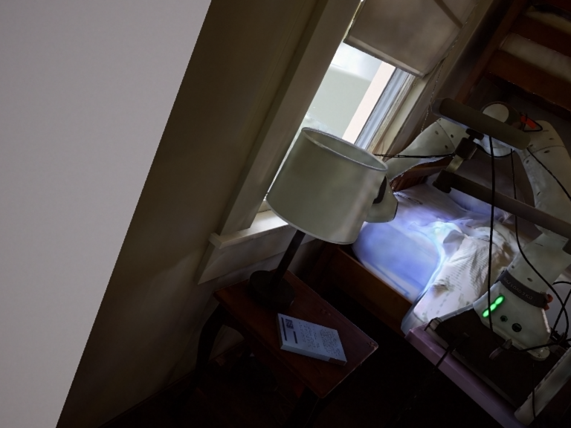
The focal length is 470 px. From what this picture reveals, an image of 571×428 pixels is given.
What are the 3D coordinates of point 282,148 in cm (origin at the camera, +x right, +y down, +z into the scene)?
(-0.7, -17.2, 122.8)

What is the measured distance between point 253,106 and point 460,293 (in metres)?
1.021

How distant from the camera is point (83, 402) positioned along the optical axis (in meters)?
1.216

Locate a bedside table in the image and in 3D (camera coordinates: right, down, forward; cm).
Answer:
(311, 305), at (8.4, 29.2, 149.1)

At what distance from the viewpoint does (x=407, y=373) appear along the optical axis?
7.623ft

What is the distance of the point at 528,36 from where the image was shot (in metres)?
1.944

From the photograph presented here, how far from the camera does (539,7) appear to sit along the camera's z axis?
2.009 m

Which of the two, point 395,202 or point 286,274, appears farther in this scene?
point 286,274

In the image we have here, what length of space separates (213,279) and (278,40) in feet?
2.386

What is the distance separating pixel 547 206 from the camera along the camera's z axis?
1.137 m

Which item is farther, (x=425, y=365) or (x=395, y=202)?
(x=425, y=365)

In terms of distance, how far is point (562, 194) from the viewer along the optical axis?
45.22 inches

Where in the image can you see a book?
(314,340)

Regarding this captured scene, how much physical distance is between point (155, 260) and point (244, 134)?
0.360m

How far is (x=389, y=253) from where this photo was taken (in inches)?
70.76

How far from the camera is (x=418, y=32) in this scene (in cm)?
151.1

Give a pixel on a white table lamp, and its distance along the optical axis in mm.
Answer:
[311,200], 1176 mm

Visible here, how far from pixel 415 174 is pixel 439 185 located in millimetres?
1425

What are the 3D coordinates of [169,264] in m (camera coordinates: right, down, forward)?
(-0.285, 0.124, 1.156)

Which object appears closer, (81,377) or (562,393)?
(81,377)
